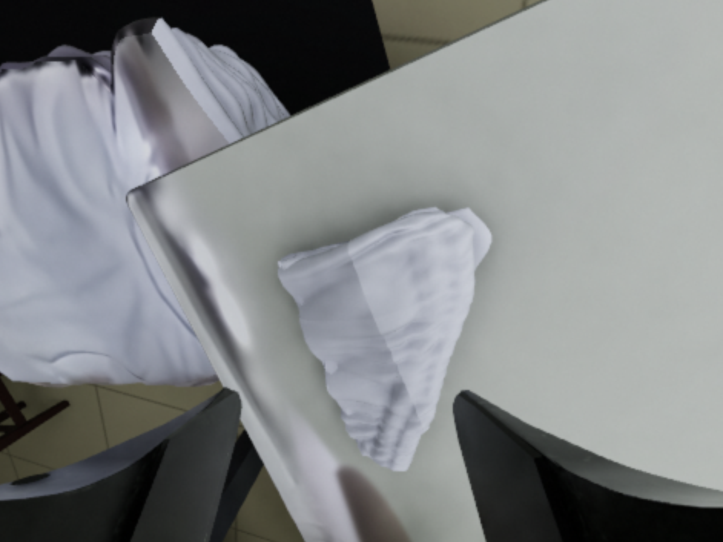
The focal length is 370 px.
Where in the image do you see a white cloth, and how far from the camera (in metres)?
(358, 321), 0.191 metres

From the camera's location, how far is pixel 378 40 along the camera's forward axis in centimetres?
85.5

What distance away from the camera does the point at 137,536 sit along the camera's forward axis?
0.068 metres

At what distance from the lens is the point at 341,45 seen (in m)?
0.869

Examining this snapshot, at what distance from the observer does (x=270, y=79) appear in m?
0.912

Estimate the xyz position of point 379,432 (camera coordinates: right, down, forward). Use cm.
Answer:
(1.0, 10.6, 22.7)

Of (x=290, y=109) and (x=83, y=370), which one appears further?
(x=290, y=109)

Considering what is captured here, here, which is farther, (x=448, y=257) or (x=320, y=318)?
(x=320, y=318)

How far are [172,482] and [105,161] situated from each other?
311mm

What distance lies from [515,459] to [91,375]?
49.0 centimetres

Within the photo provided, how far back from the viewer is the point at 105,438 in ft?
4.688

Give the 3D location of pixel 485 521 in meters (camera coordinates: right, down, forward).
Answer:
(0.038, 0.079, 0.109)

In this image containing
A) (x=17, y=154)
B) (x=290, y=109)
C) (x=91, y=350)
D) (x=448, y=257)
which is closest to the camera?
(x=448, y=257)

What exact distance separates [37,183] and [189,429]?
330 millimetres

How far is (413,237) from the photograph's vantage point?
0.575ft

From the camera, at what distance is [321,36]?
870mm

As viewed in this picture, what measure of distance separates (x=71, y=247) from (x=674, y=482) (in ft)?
1.329

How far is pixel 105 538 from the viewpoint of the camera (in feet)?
0.204
